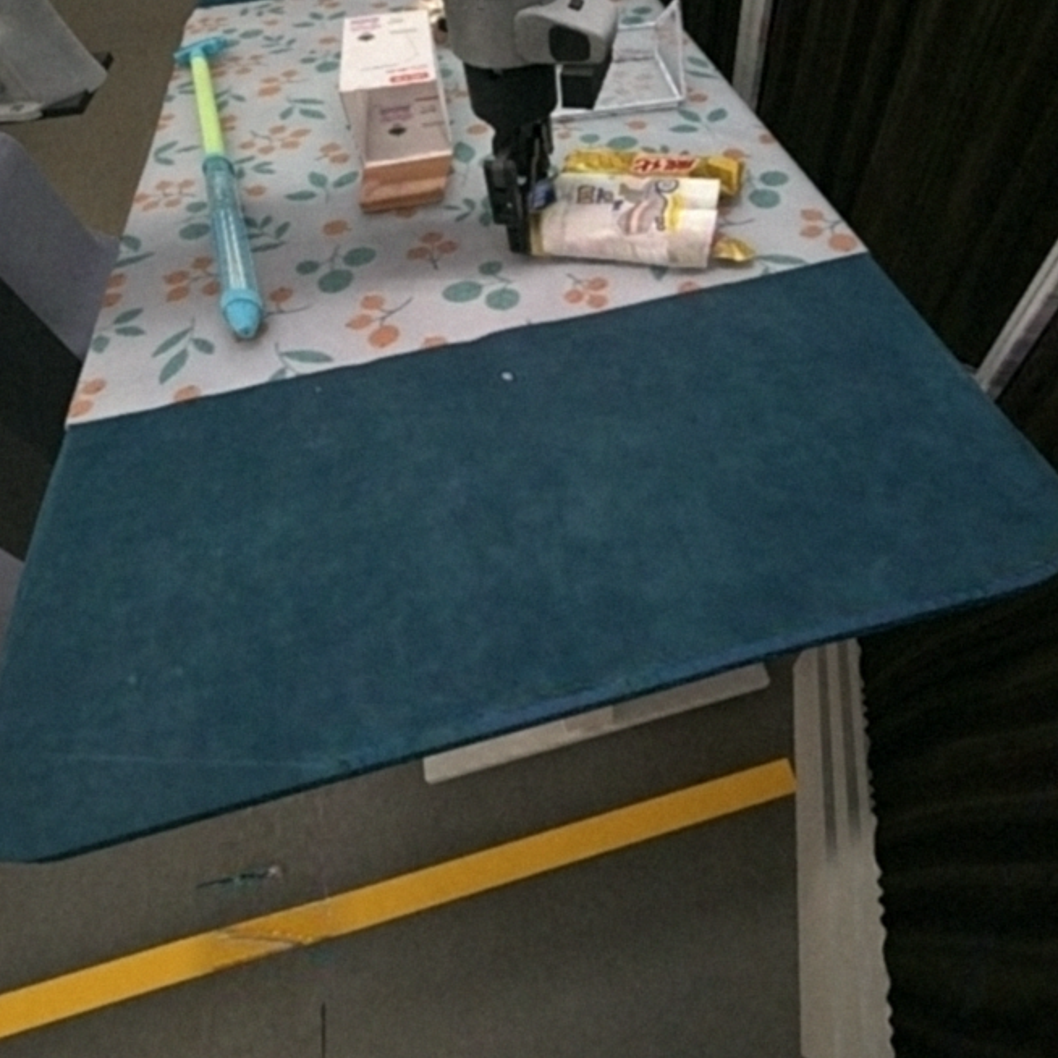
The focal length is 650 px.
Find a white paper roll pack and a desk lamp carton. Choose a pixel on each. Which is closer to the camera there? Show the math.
White paper roll pack: at (677, 227), depth ≈ 58.4 cm
Desk lamp carton: at (392, 154), depth ≈ 75.2 cm
Comparison: 58.4 < 75.2
Answer: white paper roll pack
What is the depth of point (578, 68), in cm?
48.9
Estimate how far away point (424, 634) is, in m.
0.406
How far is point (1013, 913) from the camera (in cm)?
44.4
